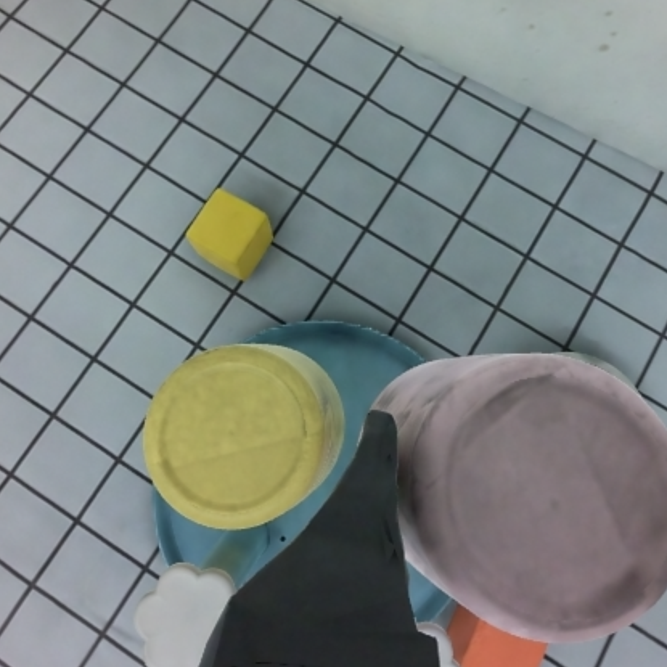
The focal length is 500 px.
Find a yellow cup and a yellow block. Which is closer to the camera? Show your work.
Yellow cup: at (243, 466), depth: about 15.3 cm
Yellow block: at (220, 243), depth: about 27.4 cm
Depths: 15.3 < 27.4
Answer: yellow cup
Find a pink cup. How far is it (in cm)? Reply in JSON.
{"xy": [571, 491], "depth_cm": 10.0}
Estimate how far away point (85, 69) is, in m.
0.33
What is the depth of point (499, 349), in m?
0.30
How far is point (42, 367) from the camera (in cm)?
29.4
